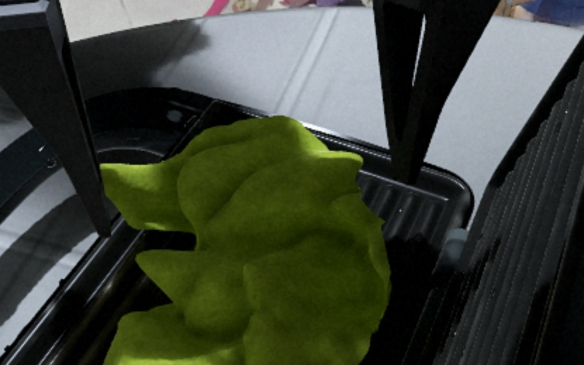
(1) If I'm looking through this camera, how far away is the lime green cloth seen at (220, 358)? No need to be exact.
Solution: 24 centimeters.
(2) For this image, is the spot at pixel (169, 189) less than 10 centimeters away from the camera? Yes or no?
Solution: No.
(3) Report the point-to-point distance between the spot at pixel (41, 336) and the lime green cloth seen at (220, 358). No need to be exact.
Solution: 8 centimeters.
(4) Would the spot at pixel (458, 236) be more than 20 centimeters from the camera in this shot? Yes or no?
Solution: Yes.
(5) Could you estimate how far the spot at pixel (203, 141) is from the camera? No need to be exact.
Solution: 31 centimeters.
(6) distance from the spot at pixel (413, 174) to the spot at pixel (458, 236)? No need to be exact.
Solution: 7 centimeters.
